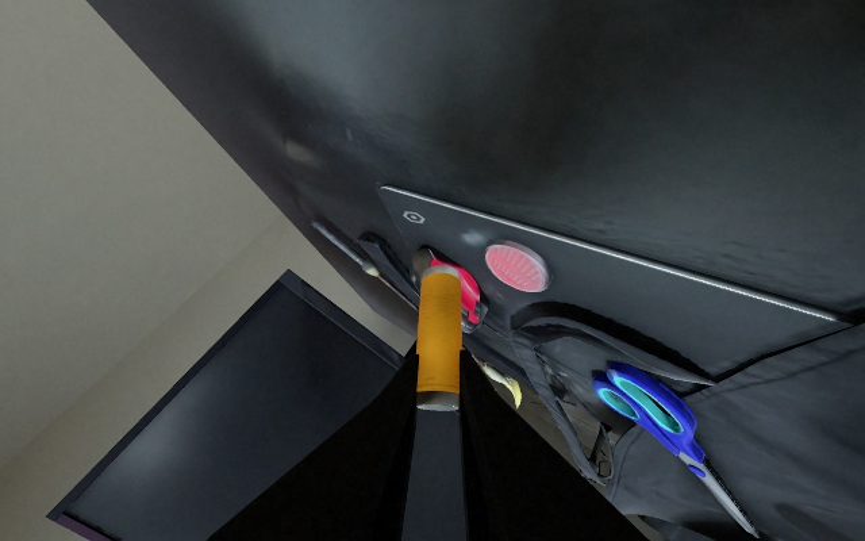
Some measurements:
How far are the gripper fingertips from the pink disc at [522, 263]? Tell me briefly.

About 11.9 cm straight-line.

The blue scissors at [679, 428] — how far ahead of the fingertips along the approach axis? Tell me briefly.

Looks like 7.9 cm.

To center the blue scissors at [679, 428] on the gripper's axis, what sideways and vertical motion is required? Tell me briefly.

19.2 cm right and 13.3 cm down, roughly.

